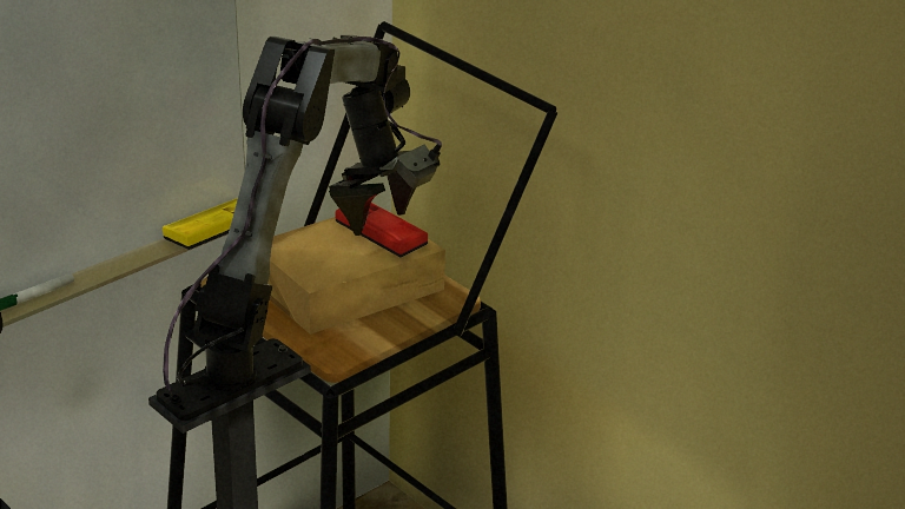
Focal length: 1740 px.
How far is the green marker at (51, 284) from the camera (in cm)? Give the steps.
Real size ≈ 9.5 cm
Opposite edges: (16, 298), (74, 277)
Size in the image = √((74 - 16)² + (298 - 277)²) = 62 px
Depth = focal length × real size / size in the image = 1740 × 9.5 / 62 = 266.6 cm
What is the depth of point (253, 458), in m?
2.418
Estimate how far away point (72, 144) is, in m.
2.501
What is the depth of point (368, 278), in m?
2.539
